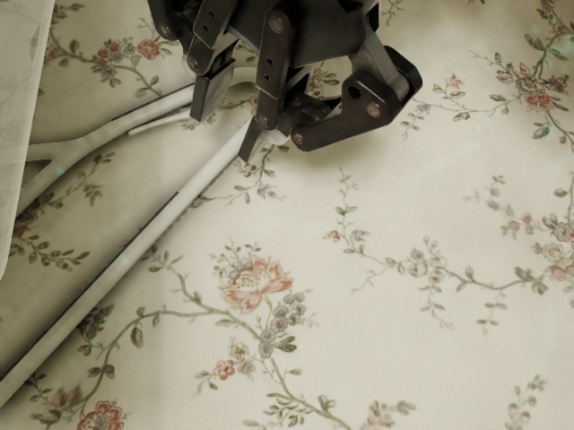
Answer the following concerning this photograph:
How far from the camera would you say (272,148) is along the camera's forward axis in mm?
339

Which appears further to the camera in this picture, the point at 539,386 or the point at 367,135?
the point at 367,135

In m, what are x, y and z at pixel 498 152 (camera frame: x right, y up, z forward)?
(0.133, 0.039, 0.335)

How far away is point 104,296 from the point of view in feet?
0.999

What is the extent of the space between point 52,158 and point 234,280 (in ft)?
0.456

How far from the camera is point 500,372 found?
287mm

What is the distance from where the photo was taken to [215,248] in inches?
12.00

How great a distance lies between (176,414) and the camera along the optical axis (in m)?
0.275

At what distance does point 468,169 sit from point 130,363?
0.745 ft

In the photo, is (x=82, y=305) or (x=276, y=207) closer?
(x=82, y=305)

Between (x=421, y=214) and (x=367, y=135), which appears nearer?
(x=421, y=214)

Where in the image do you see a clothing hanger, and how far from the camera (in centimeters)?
(127, 257), 30.3 centimeters

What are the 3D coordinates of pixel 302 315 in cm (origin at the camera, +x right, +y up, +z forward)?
(0.9, -5.7, 29.9)

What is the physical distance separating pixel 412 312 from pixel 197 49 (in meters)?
0.181

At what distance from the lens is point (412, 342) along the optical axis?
294mm

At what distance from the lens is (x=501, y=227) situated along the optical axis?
0.318 metres

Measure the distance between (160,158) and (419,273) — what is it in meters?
0.169

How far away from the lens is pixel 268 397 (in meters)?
0.284
